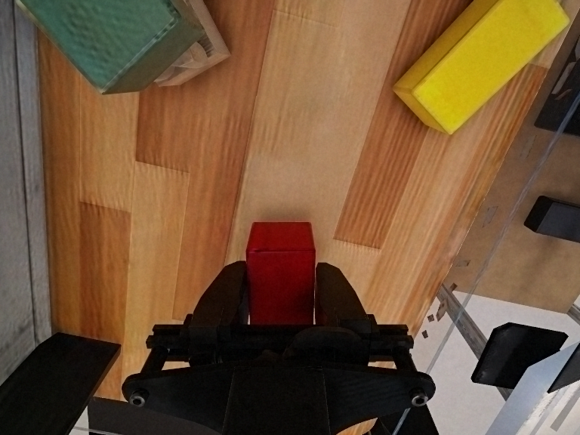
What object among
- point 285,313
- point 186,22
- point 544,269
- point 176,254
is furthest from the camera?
point 544,269

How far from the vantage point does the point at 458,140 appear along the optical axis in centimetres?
17.9

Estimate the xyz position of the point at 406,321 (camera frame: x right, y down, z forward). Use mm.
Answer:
(79, 70, 226)

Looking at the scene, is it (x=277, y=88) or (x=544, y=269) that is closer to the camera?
(x=277, y=88)

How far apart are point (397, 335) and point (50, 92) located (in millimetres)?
199

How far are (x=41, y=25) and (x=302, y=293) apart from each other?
0.406 ft

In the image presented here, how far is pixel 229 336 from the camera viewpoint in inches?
4.80

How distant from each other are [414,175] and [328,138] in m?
0.053

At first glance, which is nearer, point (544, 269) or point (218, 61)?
point (218, 61)

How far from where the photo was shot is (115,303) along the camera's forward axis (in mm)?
221

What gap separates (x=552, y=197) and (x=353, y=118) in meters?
0.585

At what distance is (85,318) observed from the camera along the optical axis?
0.739ft

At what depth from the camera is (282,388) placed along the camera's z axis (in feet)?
0.320

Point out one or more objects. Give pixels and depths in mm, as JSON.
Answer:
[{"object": "yellow block", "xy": [492, 36], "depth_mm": 133}, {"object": "red block", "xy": [277, 273], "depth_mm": 144}]

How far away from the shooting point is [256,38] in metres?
0.160

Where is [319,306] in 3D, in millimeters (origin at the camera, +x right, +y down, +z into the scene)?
(12, 36, 134)

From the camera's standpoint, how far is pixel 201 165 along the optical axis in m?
0.184

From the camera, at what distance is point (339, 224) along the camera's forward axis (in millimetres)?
198
